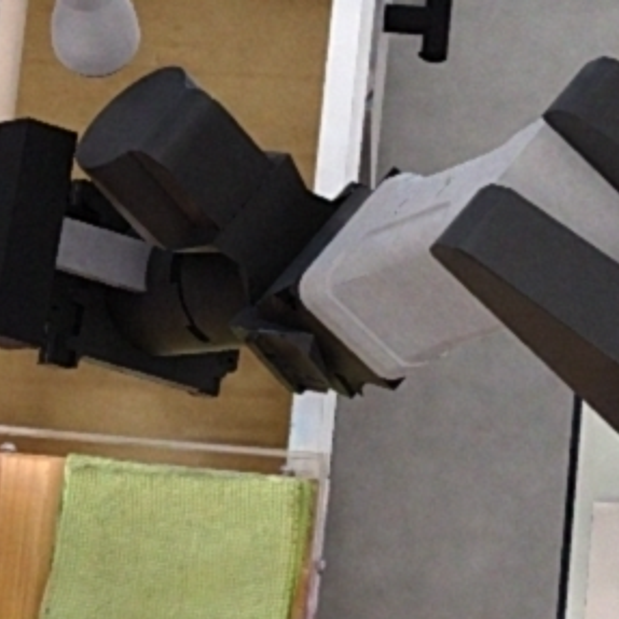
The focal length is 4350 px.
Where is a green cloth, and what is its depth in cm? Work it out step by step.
Position in the image: (221, 604)
Edges: (50, 566), (293, 595)
Size in pixels = √((293 - 50)² + (595 - 566)²) = 245 px
True size ≈ 10.4 cm
Depth = focal length · true size / size in pixels = 4350 · 10.4 / 245 = 184.7 cm
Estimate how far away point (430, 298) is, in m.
1.589
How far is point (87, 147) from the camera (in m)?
1.738
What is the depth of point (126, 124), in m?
1.728
